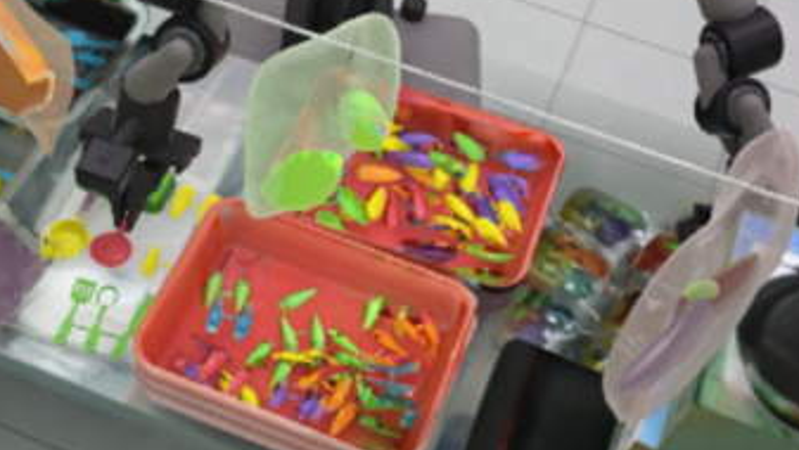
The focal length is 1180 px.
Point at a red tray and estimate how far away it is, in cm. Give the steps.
Position in the image: (342, 266)
Endpoints: (161, 284), (445, 397)
Span in the image = √((445 − 161)² + (397 − 284)²) = 306 px
Physical span ≈ 26.5 cm
Distance from the camera = focal length × physical span ÷ span in the image = 1180 × 26.5 ÷ 306 = 102.2 cm
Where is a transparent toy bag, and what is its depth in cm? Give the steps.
Position in the image: (603, 223)
Endpoints: (565, 201), (639, 251)
Span in the image = √((639 − 565)² + (251 − 201)²) = 89 px
Physical span ≈ 13.9 cm
Distance from the camera = focal length × physical span ÷ span in the image = 1180 × 13.9 ÷ 89 = 184.3 cm
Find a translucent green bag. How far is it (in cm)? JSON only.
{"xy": [304, 124], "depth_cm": 74.5}
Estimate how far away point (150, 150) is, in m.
1.069
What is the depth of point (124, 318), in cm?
109.9
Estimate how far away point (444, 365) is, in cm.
103.2
